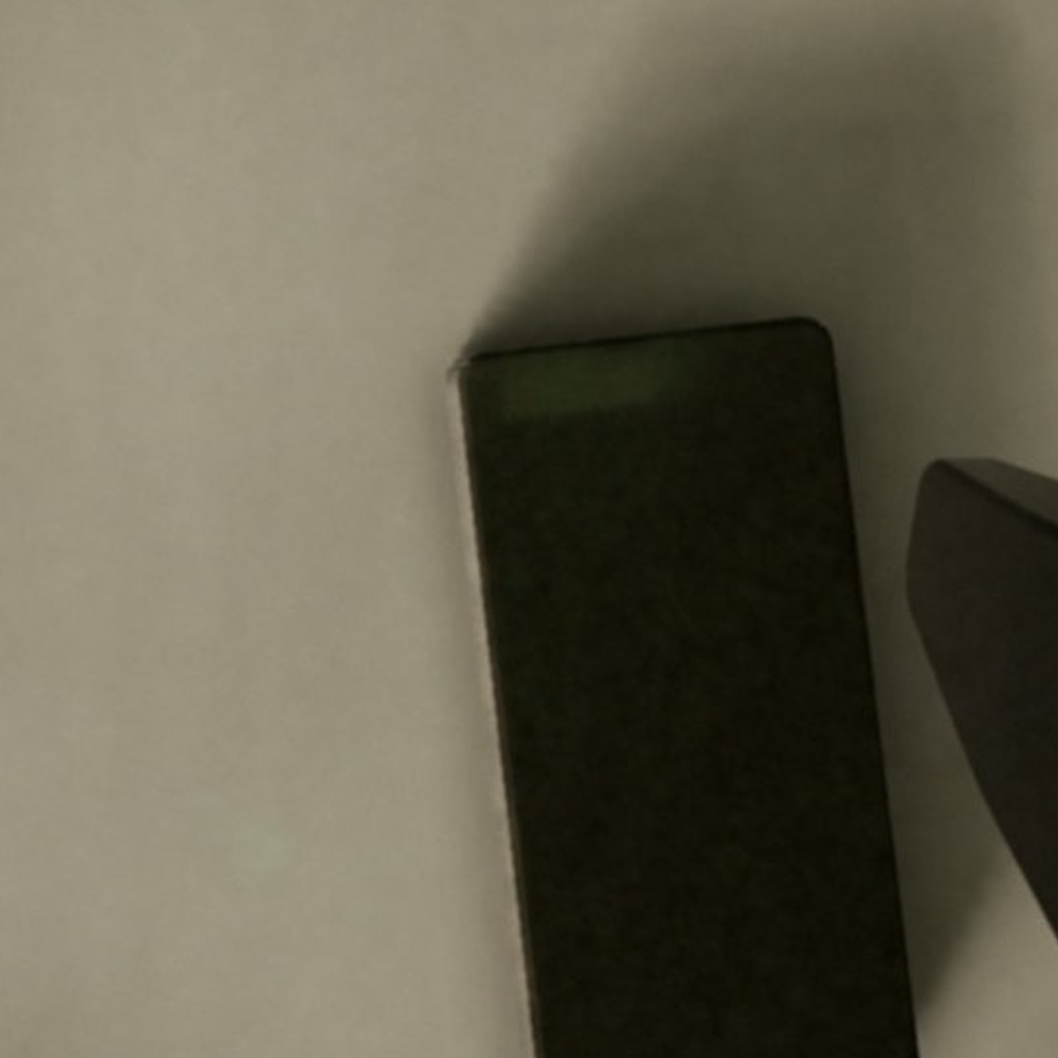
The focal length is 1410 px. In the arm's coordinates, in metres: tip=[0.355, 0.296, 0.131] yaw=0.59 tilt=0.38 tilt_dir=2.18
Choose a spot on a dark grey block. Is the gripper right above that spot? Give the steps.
Dark grey block: pixel (724, 873)
Spot straight below the gripper: (343, 447)
Gap right in the image ~ 0.050 m
Gap up in the image ~ -0.054 m
Image right, in the arm's axes = (cos(yaw), sin(yaw)) = (cos(0.59), sin(0.59)) = (0.831, 0.556)
Image up, in the arm's axes = (-sin(yaw), cos(yaw)) = (-0.556, 0.831)
Move = gap right * image right + gap up * image up = 0.050 * (0.831, 0.556) + (-0.054) * (-0.556, 0.831) = (0.072, -0.017) m
New position = tip + move = (0.355, 0.296) + (0.072, -0.017) = (0.427, 0.279) m
Distance to move = sqrt(0.072**2 + (-0.017)**2) = 0.074 m
Lined up (within 0.02 m)? 0.074 >= 0.02, so no
